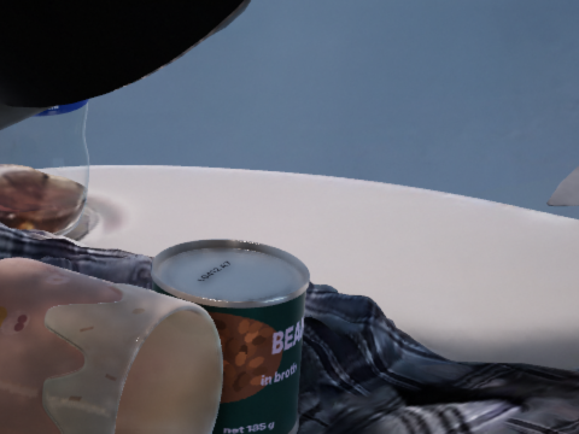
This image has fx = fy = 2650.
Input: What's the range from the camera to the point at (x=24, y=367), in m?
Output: Approximately 1.025 meters
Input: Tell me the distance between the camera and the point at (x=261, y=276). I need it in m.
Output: Approximately 1.110 meters
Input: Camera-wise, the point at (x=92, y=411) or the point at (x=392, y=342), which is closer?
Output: The point at (x=92, y=411)
